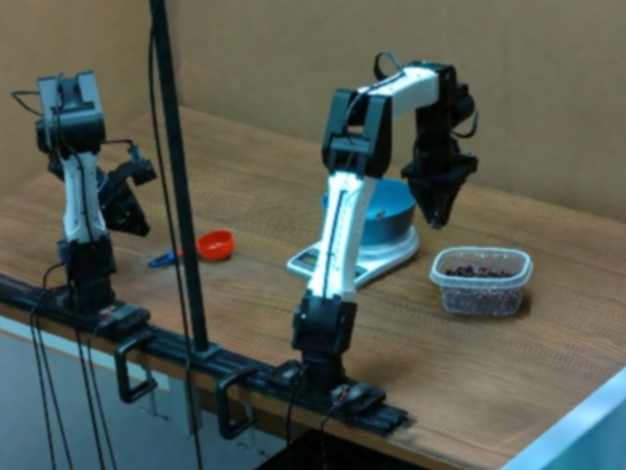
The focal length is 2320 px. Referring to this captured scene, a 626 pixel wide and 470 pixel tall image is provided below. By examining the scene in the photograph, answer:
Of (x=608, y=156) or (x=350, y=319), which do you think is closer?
(x=350, y=319)

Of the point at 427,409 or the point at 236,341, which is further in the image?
the point at 236,341

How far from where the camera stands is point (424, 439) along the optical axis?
3.51m

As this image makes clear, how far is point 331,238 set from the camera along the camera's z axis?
356.5 cm

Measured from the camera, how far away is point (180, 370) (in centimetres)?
377.4

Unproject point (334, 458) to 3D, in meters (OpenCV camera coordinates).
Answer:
(0.037, 0.394, 4.089)

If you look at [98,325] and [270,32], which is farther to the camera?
[270,32]

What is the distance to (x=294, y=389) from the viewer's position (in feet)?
11.75

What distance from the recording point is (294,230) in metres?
4.19

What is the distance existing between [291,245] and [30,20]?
69.1 centimetres

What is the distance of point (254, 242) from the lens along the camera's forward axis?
4.16 metres

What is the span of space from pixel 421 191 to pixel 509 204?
419mm

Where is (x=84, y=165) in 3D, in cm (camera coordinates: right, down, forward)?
(-36.8, -11.1, 373.3)

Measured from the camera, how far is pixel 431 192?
387.2 centimetres

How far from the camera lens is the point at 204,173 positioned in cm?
444.7

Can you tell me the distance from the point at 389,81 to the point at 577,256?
1.891ft

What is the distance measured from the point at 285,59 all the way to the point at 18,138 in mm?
541
